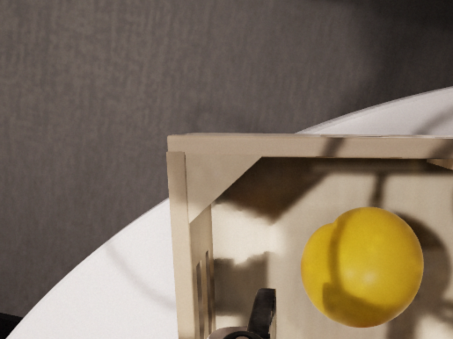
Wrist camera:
Which way is the yellow round fruit @ (385, 256) from the fingertips, left or right, and how far?
It's 0.5 cm to the right.

Must the end effector translate rightward to align with the spot at (46, 325)?
no

Distance, please: fingertips to the spot at (384, 251).
Roughly 2.6 cm.

